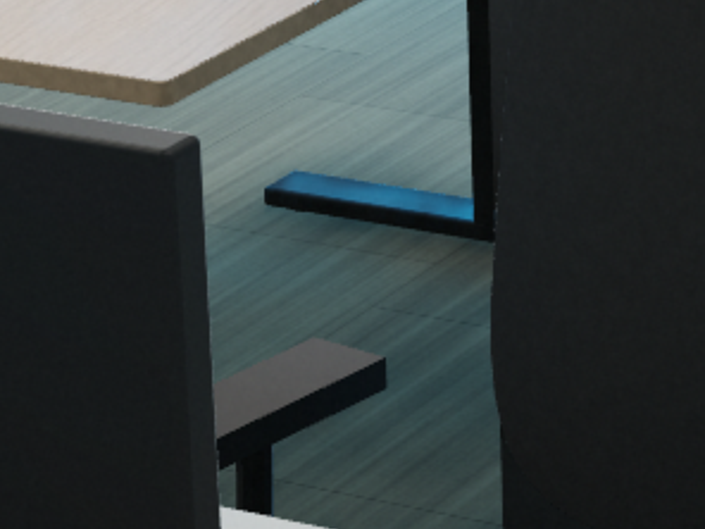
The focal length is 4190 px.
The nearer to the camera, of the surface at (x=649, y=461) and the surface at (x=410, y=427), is the surface at (x=649, y=461).
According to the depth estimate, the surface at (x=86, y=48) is 3.89 m from the camera.
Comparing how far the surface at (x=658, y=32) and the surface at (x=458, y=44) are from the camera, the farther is the surface at (x=458, y=44).
